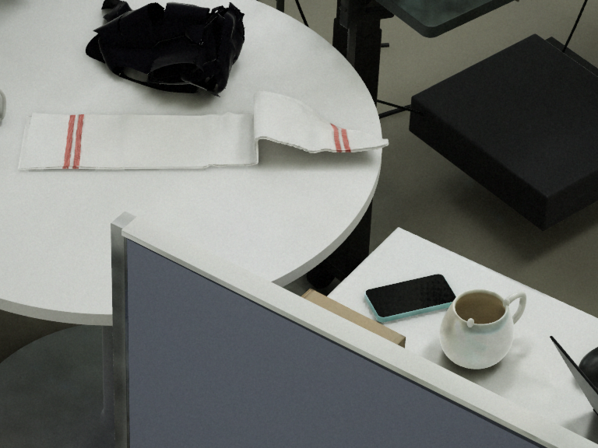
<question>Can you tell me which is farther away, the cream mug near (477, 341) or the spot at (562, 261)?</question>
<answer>The spot at (562, 261)</answer>
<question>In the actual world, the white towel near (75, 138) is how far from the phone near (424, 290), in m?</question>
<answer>0.69 m</answer>
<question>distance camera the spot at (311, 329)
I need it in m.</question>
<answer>3.38 m</answer>
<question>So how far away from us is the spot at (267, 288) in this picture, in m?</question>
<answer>3.42 m</answer>
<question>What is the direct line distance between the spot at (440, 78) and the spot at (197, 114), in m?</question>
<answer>1.40 m</answer>
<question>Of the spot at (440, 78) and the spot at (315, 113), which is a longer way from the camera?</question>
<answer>The spot at (440, 78)</answer>
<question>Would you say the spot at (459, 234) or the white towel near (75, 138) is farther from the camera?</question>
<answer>The spot at (459, 234)</answer>
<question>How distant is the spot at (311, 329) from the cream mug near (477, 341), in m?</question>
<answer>0.72 m</answer>
